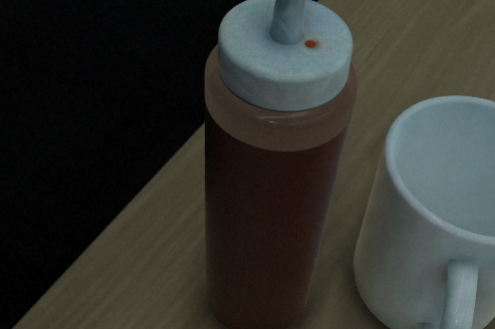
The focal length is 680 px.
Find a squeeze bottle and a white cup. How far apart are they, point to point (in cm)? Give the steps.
Squeeze bottle: pixel (284, 176), depth ≈ 21.5 cm
White cup: pixel (458, 189), depth ≈ 33.1 cm
Offset across the image ≈ 8.0 cm
Depth offset = 33.1 - 21.5 = 11.6 cm
Total distance = √(offset across the image² + depth offset²) = √(8.0² + 11.6²) = 14.1 cm
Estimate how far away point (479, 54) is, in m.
0.455
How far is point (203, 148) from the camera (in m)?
0.373
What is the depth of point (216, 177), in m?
0.229
